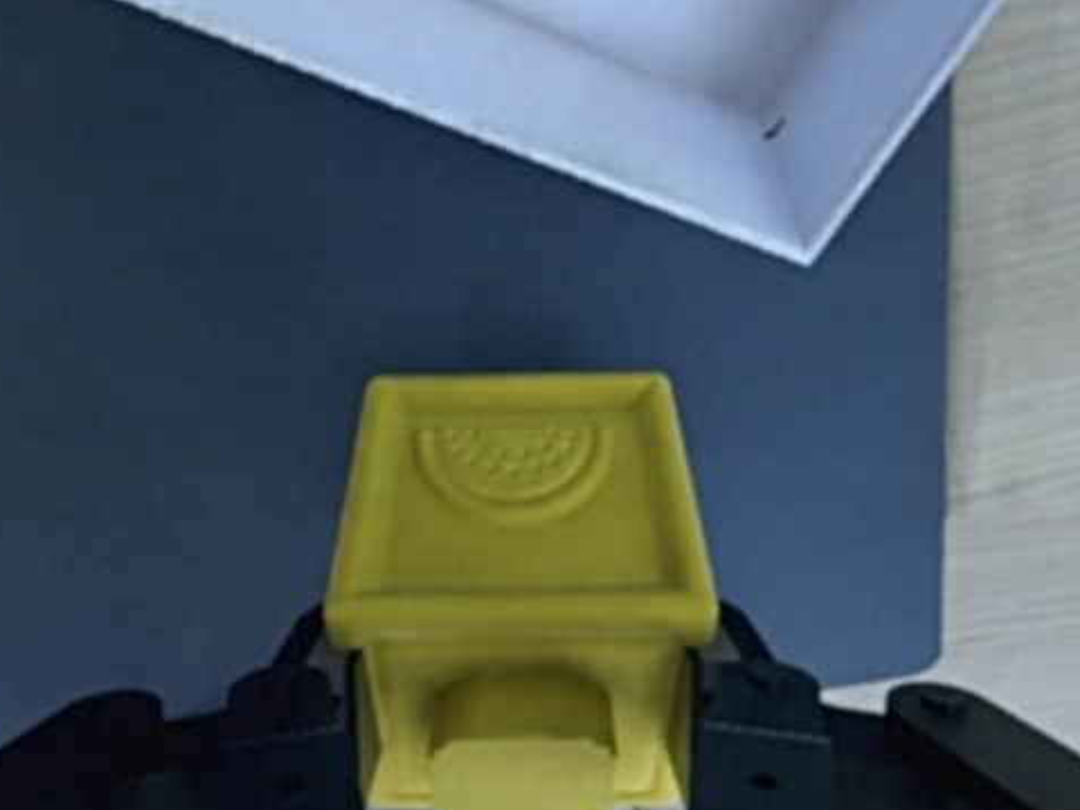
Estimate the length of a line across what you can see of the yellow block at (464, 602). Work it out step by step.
Real size ≈ 5.1 cm
Endpoints: (326, 602), (714, 602)
Size in the image = 714 − 326 = 388 px
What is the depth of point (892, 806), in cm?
10.1
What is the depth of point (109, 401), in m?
0.202
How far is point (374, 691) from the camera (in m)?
0.130
